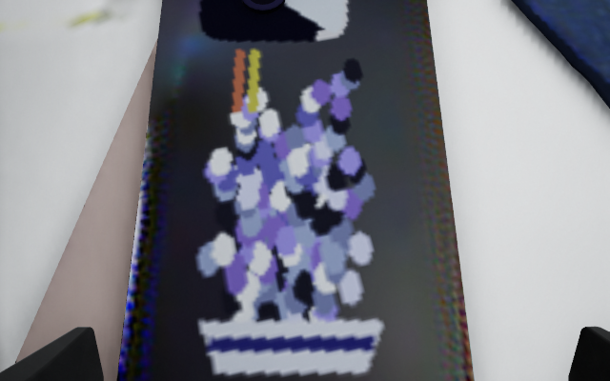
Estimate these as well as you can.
depth from camera for the surface at [290, 292]
Reply in plain English.
=> 13.0 cm, roughly.
Distance of the surface at [259, 162] from camera < 6 cm? Answer yes or no.
=> No
At what distance from the camera does the surface at [111, 270] appear? Reply in plain English.
=> Somewhere near 14.1 cm.
Would you say the surface at [321, 364] sits under 8 cm away from the camera? Answer yes or no.
=> No
how far away is the surface at [321, 364] from the surface at [380, 277]
Reply in plain English.
=> My estimate is 2.4 cm.
Please tell me the depth of the surface at [380, 277] as seen from the camera. Reply in plain English.
=> The camera is 13.1 cm from the surface at [380, 277].
